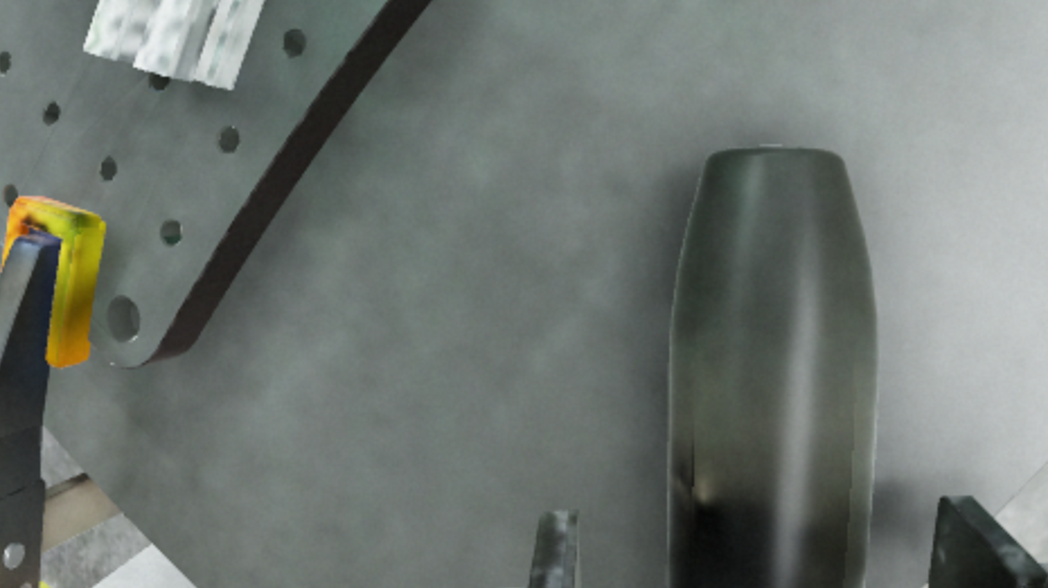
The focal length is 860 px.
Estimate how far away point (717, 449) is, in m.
0.14
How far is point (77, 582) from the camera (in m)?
1.41
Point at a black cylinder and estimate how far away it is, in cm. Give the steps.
Position in the image: (749, 465)
Opposite edges: (669, 438), (876, 442)
Apparent size = sqrt((876 - 669)**2 + (442 - 438)**2) = 207 px
Actual size ~ 3.7 cm
Depth = focal length * actual size / apparent size = 860 * 3.7 / 207 = 15.4 cm
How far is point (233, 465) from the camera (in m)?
0.20
